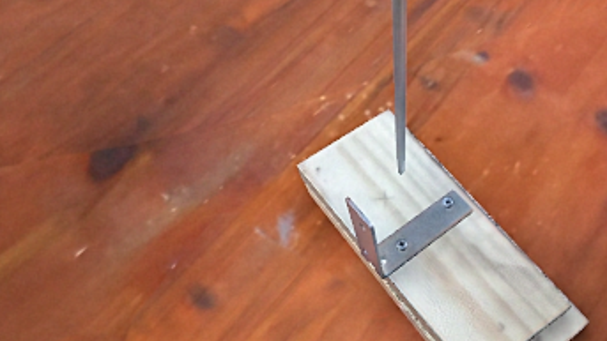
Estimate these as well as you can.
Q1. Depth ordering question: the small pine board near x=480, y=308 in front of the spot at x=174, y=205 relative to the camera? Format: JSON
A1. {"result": true}

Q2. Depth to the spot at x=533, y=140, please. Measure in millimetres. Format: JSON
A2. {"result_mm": 292}

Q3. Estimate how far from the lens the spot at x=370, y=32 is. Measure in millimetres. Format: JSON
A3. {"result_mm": 371}

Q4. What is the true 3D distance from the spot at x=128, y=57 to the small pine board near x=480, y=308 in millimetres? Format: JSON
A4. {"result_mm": 315}

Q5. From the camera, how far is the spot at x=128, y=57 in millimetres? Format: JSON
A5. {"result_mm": 401}

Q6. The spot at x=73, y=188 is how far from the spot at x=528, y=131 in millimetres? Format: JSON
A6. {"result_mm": 296}

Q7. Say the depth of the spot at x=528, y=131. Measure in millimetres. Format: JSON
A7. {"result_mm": 296}

